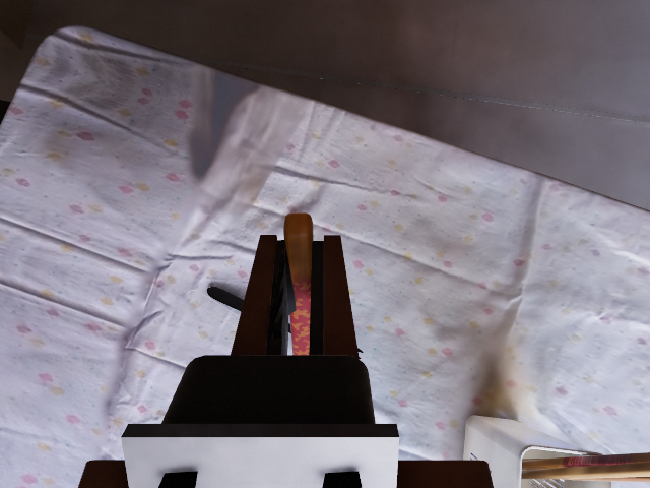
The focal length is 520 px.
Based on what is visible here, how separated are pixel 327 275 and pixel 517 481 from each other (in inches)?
12.54

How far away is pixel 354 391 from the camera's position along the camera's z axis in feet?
0.198

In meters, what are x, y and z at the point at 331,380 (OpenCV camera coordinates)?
(0.001, 0.016, 0.062)

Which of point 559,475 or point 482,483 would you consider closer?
point 482,483

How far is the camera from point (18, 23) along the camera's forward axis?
136.7 centimetres

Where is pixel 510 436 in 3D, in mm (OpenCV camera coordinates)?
(146, 152, 413)

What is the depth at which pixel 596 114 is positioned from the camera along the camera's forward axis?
4.464 ft

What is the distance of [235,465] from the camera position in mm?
52

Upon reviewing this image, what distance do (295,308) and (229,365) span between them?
8.4 cm

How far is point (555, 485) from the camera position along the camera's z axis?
442mm

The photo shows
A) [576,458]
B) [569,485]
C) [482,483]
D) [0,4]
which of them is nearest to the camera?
[482,483]

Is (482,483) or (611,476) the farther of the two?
(611,476)

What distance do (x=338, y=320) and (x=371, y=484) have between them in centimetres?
6.1

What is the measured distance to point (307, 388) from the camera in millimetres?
61

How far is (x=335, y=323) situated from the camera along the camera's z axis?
0.113 metres

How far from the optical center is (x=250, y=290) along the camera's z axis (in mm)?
120

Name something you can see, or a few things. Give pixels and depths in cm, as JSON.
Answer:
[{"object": "wooden chopstick", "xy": [623, 472], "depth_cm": 32.7}, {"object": "black plastic fork", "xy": [229, 301], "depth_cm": 54.3}]
